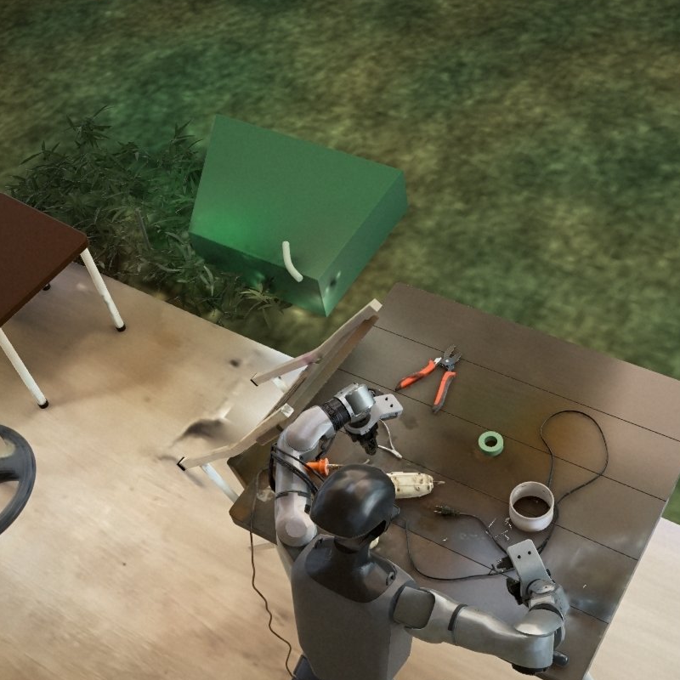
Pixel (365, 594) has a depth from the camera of 5.5 ft.
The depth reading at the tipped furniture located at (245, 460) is 8.4 ft.
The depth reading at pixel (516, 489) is 6.8 ft.
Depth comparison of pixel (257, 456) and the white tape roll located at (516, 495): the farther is pixel (257, 456).
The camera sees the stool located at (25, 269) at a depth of 10.7 ft.
